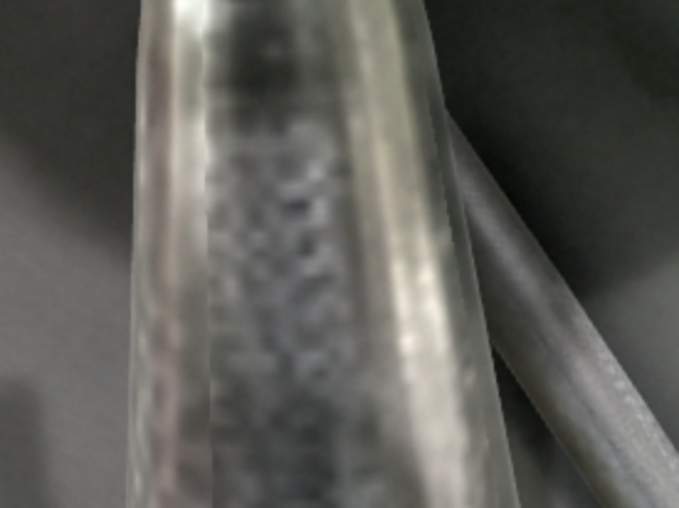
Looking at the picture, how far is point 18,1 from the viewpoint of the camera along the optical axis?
220mm

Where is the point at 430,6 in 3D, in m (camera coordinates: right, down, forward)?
(0.015, -0.041, 0.223)

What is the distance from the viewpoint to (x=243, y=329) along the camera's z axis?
6.8 centimetres

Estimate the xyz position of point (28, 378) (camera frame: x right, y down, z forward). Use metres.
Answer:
(-0.050, 0.020, 0.224)

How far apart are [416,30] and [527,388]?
0.153m

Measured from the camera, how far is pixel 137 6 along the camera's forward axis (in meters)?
0.221

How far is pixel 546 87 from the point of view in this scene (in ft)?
0.738

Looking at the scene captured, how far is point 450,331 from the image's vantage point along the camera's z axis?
0.072 meters

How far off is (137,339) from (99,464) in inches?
6.18

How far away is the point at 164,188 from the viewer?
0.070m

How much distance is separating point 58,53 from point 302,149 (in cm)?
16.2

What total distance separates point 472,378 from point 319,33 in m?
0.020

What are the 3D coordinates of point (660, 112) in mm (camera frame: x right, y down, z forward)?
(54, -24, 226)

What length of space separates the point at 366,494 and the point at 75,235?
0.527 ft

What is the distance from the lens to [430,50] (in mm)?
72

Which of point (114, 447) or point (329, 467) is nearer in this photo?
point (329, 467)

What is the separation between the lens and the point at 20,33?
0.723 ft

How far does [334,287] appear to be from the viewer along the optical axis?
2.67 inches

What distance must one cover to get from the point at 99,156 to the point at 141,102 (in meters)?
0.153
